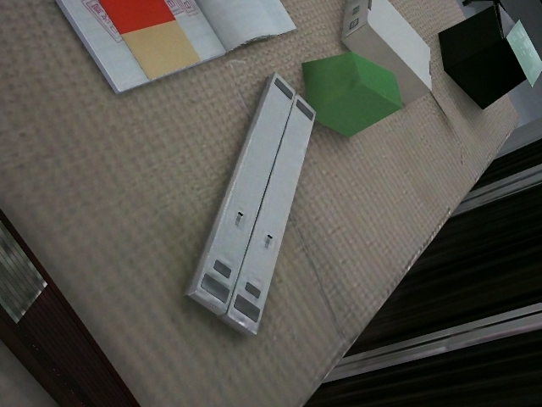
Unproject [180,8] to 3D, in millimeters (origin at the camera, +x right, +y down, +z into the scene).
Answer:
(-77, -166, 523)

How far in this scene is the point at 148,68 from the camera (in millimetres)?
465

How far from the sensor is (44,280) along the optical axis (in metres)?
0.323

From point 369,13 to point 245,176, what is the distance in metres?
0.340

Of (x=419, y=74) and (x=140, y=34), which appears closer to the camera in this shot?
(x=140, y=34)

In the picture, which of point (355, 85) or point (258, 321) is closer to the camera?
point (258, 321)

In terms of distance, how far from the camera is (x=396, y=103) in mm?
609

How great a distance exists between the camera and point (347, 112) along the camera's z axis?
2.006 feet

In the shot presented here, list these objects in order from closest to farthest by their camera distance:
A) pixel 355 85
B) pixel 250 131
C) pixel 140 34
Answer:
pixel 140 34
pixel 250 131
pixel 355 85

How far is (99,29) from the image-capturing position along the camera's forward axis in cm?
44.5

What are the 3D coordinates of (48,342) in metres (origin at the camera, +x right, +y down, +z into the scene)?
(-0.115, 0.072, 0.316)

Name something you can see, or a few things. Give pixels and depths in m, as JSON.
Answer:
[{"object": "green block", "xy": [345, 80], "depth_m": 0.590}, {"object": "open notebook", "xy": [259, 21], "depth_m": 0.580}, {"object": "folded long grey stand", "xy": [268, 153], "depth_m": 0.518}, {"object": "open black box", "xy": [483, 66], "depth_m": 0.933}]

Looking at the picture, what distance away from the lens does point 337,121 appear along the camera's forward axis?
0.625 metres

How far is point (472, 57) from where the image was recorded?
0.919 meters

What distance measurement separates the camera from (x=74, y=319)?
32.8 centimetres

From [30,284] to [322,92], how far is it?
37.3cm

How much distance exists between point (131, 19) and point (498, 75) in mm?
663

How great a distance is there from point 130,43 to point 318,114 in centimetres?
21.5
